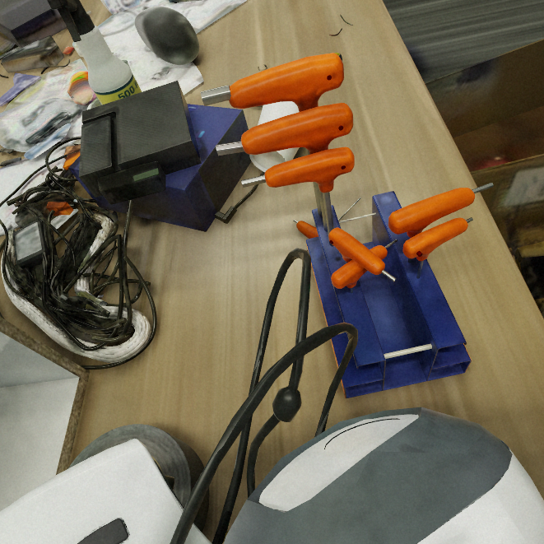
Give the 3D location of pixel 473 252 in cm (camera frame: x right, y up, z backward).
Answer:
(24.3, 2.4, -46.2)

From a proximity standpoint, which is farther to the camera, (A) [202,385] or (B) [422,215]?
(A) [202,385]

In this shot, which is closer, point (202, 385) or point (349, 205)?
point (202, 385)

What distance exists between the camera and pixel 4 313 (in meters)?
0.551

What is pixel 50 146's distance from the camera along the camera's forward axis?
0.752m

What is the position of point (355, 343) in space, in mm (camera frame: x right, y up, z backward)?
(51, -44, -233)

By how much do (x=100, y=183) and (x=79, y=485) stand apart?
0.411 metres

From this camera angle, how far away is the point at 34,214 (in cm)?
63.0

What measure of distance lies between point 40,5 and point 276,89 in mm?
1181

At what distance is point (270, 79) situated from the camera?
30.2 cm

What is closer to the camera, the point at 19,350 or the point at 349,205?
the point at 19,350

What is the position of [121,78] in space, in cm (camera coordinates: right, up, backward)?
(-23.0, 29.6, -61.8)

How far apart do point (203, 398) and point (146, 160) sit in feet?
0.985

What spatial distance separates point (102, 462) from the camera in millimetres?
171

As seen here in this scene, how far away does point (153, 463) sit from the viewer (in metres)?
0.176

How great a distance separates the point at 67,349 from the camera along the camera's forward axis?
482 mm

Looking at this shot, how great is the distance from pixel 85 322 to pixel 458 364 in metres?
0.433

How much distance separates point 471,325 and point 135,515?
0.371 meters

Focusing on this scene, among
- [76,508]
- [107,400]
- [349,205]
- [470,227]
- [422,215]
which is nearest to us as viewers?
[76,508]

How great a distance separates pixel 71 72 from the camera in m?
0.949

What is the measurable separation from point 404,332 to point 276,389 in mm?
152

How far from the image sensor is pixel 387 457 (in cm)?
11.7

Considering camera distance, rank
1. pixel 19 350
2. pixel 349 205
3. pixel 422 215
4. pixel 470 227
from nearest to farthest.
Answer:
pixel 422 215, pixel 19 350, pixel 470 227, pixel 349 205
